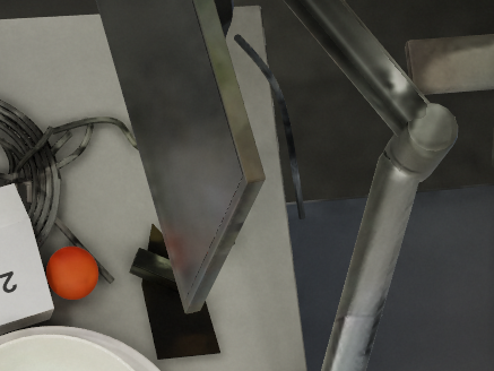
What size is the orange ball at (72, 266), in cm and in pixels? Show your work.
Actual size ≈ 4.3 cm
Edge pixels: (72, 246), (72, 299)
Size in pixels = 299 - 246 = 53 px
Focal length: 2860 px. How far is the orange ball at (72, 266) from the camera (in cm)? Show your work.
Depth = focal length × actual size / size in pixels = 2860 × 4.3 / 53 = 232.0 cm
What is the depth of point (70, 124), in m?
2.323
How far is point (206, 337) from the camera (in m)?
2.290
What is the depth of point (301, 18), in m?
2.074
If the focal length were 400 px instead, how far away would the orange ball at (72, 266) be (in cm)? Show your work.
Depth = focal length × actual size / size in pixels = 400 × 4.3 / 53 = 32.5 cm
